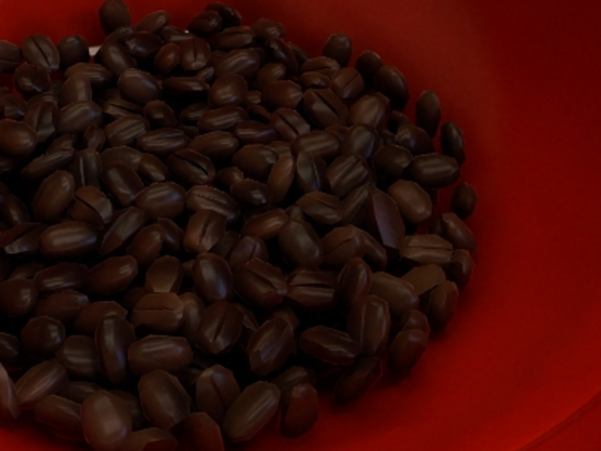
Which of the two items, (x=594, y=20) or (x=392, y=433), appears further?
(x=594, y=20)

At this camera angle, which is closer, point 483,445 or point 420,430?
point 483,445

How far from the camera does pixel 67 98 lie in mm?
162

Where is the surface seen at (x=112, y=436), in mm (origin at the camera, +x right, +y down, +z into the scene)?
(-26, 29, 116)

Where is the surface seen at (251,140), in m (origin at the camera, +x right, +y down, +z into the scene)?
(-0.009, -0.016, 0.157)

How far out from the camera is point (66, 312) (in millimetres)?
132

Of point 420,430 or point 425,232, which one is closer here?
point 420,430

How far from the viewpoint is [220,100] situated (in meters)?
0.163

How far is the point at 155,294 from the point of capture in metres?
0.132

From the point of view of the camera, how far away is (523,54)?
161 millimetres

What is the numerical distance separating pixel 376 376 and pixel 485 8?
79 mm

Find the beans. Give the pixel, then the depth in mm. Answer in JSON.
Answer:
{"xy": [23, 137], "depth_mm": 149}

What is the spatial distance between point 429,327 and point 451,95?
0.176 ft

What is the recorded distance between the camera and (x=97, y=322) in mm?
129

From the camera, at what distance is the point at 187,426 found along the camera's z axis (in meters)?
0.118

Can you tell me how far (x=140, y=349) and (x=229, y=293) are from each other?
18 millimetres

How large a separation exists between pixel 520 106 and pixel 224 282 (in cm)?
6.6

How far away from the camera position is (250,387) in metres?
0.126
